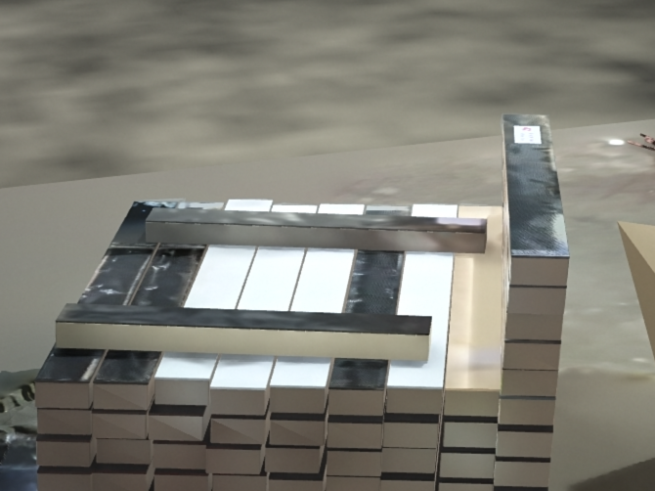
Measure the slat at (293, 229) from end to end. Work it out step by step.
Real size ≈ 32.2 cm
Endpoints: (145, 224), (486, 236)
Apparent size = √((486 - 145)² + (236 - 224)²) = 341 px
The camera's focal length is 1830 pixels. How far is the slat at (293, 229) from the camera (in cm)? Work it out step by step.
Depth = focal length · real size / apparent size = 1830 · 32.2 / 341 = 172.8 cm
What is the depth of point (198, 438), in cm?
144.7
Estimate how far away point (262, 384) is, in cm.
143.2
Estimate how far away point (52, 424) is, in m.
1.456
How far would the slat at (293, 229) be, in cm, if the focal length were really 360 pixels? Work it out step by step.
Depth = focal length · real size / apparent size = 360 · 32.2 / 341 = 34.0 cm
